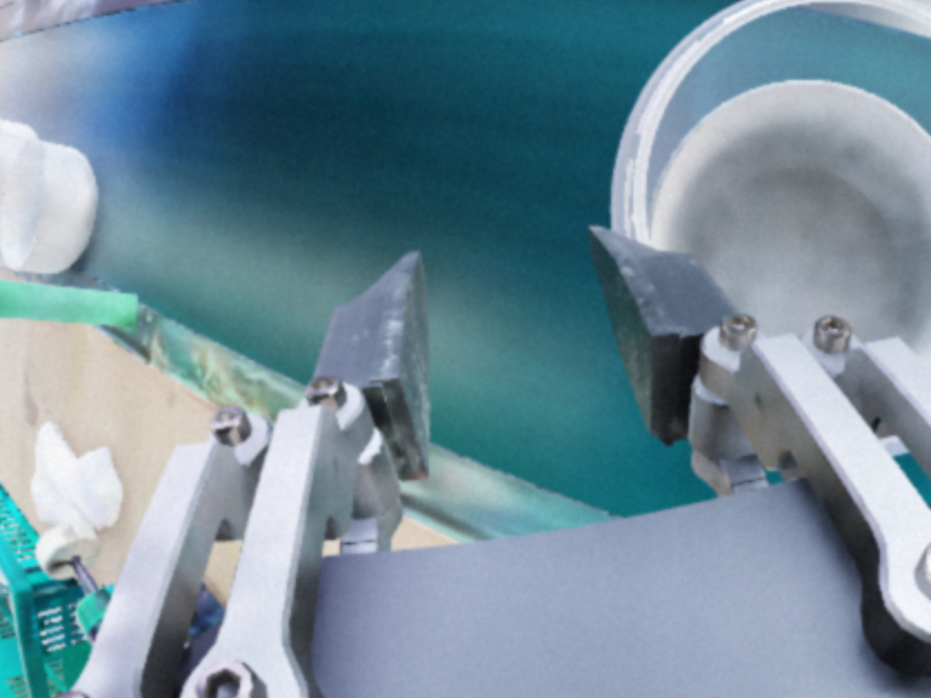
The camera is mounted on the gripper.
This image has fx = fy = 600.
1. Tell me which way, left or right, the TCP should go for the surface at (436, 216).
left
2. Advance the TCP 5 inches along its approach direction: would it remain short of the surface at (436, 216)?
yes
3. What distance along the pointing axis separates the jaws from the surface at (727, 290) (inches)?
6.5
4. Would the hand remain short of the surface at (261, 201) following a 20 inches forward move along its axis?
no
5. Relative to my fingertips, how far to the side is the surface at (727, 290) (inches)? Count right as positive.
5.8
